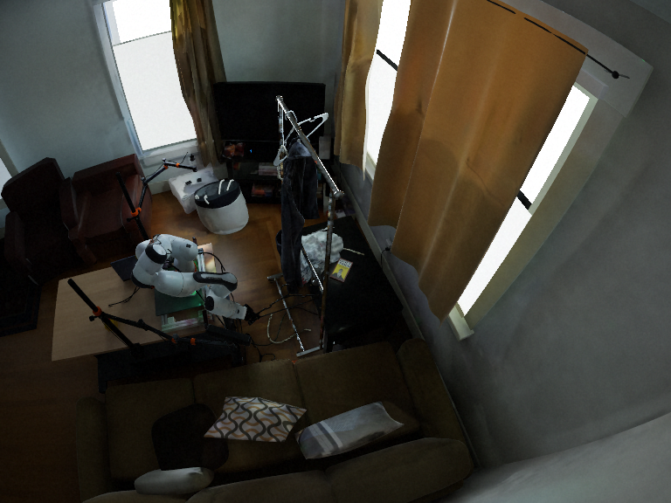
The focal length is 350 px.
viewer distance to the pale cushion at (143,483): 126 cm
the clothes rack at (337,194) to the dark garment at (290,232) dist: 51 cm
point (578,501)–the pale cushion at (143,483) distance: 179 cm
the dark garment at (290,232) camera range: 166 cm
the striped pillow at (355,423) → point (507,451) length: 94 cm
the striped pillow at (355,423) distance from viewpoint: 167 cm
